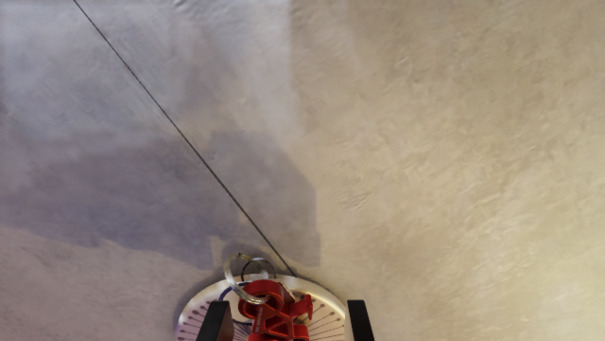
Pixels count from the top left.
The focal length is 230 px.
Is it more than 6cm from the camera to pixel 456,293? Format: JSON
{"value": true}
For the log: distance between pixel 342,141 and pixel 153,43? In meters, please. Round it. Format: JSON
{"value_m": 0.08}
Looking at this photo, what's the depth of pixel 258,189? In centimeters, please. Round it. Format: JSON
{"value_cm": 10}
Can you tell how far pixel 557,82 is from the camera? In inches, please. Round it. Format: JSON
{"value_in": 3}
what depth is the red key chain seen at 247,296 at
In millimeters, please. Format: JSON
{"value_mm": 91}
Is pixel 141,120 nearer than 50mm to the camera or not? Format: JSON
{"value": false}
